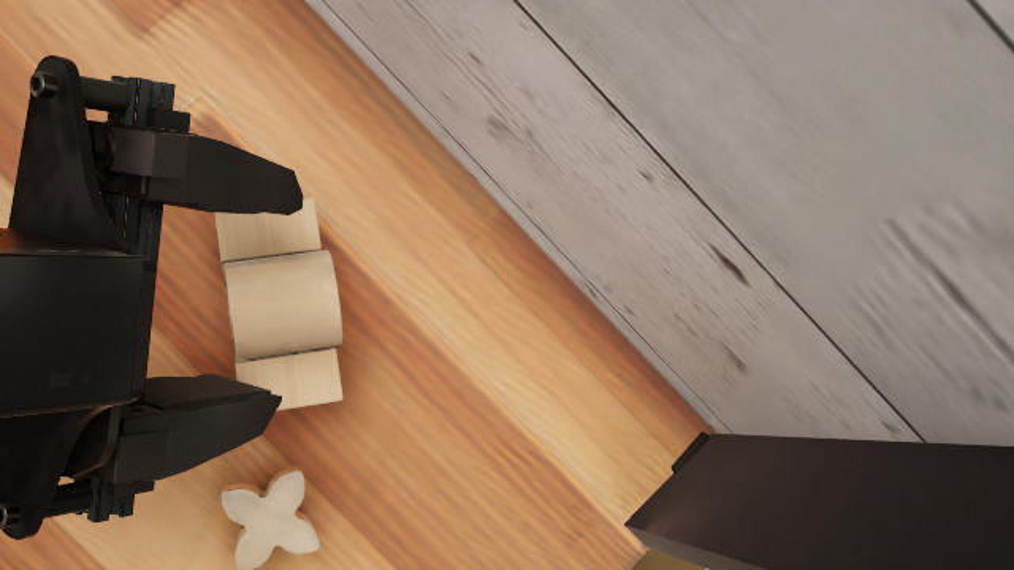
1. How wide is the wooden cylinder, so I know how far to open the claw?
3.0 centimetres
2. I'd like the distance from the camera to the wooden plus.
31.3 centimetres
3. Find the depth of the wooden cylinder.
30.2 centimetres
